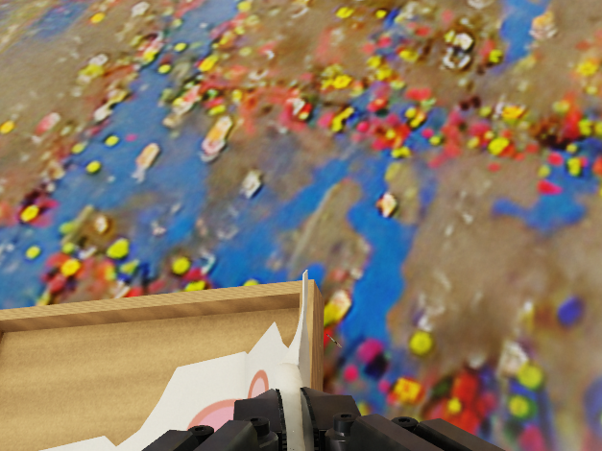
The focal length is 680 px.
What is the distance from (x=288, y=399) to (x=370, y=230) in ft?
0.765

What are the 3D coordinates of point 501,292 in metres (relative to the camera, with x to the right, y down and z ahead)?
(0.111, 0.037, 0.390)

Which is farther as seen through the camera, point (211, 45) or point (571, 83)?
point (211, 45)

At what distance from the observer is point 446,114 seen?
47.4 centimetres

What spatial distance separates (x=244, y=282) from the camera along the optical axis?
439mm

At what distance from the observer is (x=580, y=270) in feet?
1.265

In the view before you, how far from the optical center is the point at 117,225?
1.631 feet

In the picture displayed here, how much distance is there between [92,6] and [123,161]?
248 millimetres

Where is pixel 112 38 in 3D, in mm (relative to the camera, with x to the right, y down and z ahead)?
(-183, -182, 643)

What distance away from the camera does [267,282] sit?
43.4cm

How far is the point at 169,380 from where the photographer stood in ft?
1.322

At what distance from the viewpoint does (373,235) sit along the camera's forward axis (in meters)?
0.433

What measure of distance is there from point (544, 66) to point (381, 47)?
0.400 feet

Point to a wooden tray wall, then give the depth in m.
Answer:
[124,305], 0.421 m

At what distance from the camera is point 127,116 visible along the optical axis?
0.568 meters

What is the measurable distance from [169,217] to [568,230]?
26.2 cm

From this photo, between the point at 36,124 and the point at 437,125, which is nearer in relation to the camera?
the point at 437,125

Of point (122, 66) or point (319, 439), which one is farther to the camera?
point (122, 66)
